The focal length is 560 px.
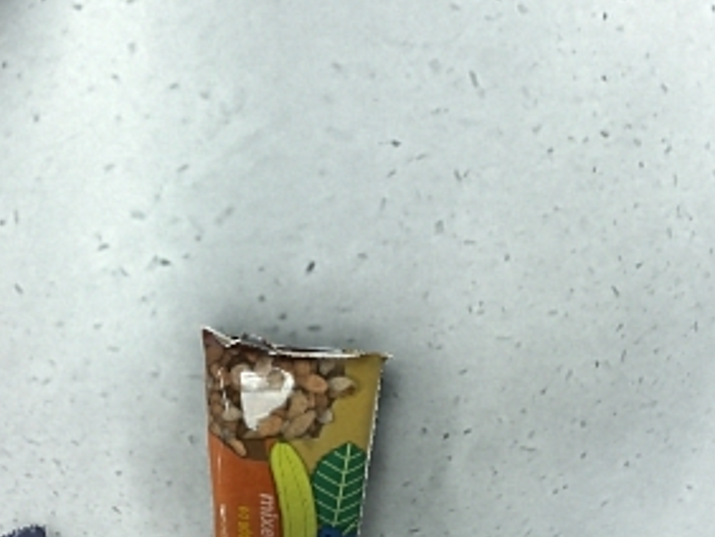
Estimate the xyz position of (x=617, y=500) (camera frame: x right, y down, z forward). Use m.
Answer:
(0.099, 0.080, 0.180)

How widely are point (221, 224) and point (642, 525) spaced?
0.624ft

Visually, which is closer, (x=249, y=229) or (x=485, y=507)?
(x=249, y=229)

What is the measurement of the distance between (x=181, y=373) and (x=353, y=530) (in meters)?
0.063

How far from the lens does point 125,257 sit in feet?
0.443

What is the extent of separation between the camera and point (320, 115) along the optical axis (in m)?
0.133

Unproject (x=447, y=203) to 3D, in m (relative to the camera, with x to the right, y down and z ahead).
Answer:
(0.023, -0.017, 0.144)

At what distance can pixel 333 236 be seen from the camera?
0.464 ft

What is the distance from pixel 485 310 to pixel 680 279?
69 millimetres

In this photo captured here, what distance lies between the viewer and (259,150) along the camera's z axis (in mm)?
134

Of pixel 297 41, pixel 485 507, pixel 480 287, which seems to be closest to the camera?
pixel 297 41

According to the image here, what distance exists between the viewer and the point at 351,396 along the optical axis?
0.415 ft

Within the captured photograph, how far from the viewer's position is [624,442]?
173 mm

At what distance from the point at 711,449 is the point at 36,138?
247 millimetres

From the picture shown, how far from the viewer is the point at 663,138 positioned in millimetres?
147

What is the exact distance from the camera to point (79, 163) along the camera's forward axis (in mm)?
127

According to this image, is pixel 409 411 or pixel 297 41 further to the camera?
pixel 409 411
